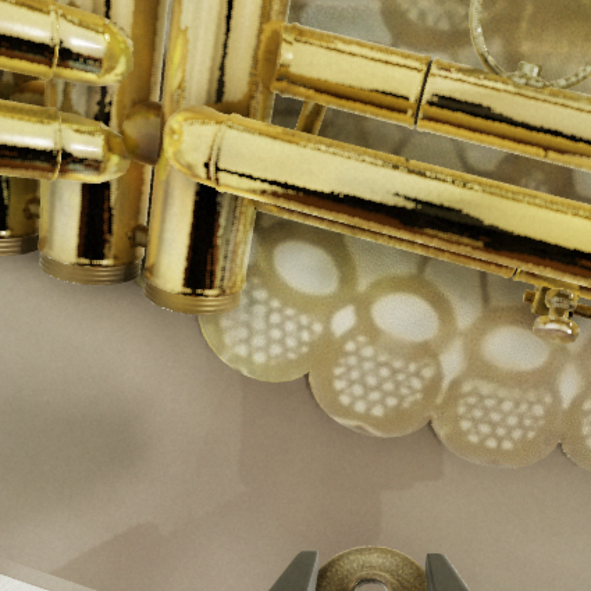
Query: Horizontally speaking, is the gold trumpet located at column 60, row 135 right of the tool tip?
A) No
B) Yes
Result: A
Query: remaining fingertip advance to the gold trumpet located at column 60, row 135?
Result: 0.028m.
